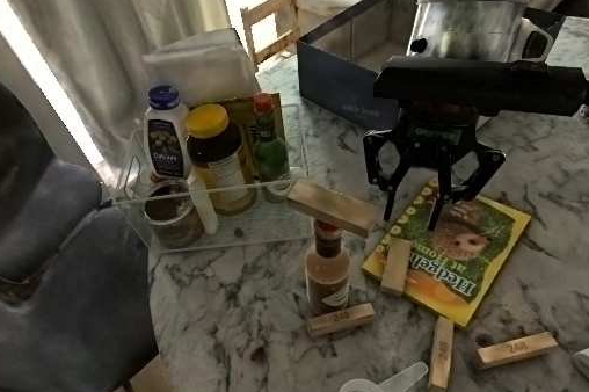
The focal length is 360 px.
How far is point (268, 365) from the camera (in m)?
0.419
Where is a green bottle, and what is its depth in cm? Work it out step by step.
Pixel: (277, 162)
Edges: (254, 146), (283, 142)
Size in the image = sqrt((283 - 254)^2 + (146 - 142)^2) = 29 px
Physical size ≈ 4.1 cm
Depth = focal length * physical size / size in the image = 360 * 4.1 / 29 = 50.9 cm
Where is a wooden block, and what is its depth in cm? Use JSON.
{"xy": [393, 262], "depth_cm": 44.4}
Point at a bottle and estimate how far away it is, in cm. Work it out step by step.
Pixel: (327, 273)
Edges: (305, 265), (350, 268)
Size in the image = sqrt((350 - 305)^2 + (268 - 265)^2) = 45 px
Physical size ≈ 4.6 cm
Depth = focal length * physical size / size in the image = 360 * 4.6 / 45 = 36.8 cm
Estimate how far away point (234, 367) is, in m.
0.425
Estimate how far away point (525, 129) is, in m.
0.571
